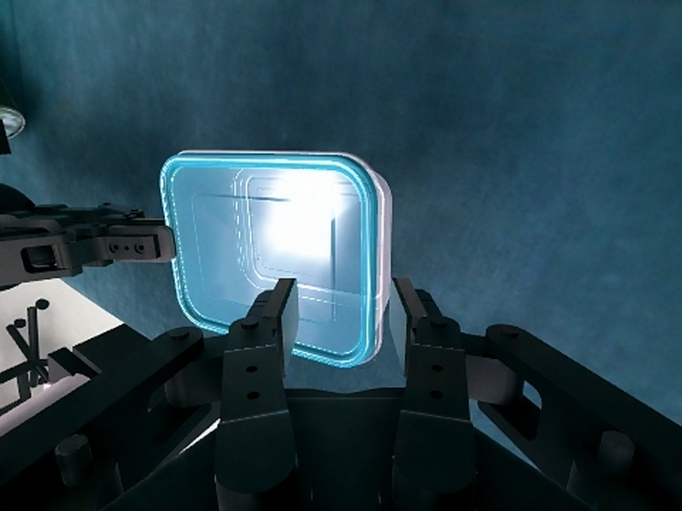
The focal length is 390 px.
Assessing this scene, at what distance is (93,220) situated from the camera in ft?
0.85

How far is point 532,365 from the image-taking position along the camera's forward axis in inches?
3.63

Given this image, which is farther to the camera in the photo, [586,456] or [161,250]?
[161,250]

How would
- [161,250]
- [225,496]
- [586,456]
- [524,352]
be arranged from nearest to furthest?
[225,496] < [586,456] < [524,352] < [161,250]

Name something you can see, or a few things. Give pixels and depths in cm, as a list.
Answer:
- teal lid (324, 249): 19.6 cm
- clear plastic container (381, 250): 18.6 cm

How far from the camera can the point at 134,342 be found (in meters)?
0.51

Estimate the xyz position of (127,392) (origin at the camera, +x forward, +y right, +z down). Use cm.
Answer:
(8.4, -4.6, 3.0)

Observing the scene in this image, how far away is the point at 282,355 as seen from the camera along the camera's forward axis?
0.407ft

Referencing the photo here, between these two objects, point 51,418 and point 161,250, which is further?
point 161,250

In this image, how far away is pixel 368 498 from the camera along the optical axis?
2.38 inches

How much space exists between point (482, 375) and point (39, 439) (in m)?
0.10

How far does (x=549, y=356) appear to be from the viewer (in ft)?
0.31

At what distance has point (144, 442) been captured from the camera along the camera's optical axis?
0.296ft

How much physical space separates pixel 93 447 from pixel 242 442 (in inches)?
1.53

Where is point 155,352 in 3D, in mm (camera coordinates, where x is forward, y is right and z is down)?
(99, -47, 25)

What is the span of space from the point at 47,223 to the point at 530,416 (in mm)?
268

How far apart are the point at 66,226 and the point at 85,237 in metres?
0.02

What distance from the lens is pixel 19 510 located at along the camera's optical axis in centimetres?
6.5
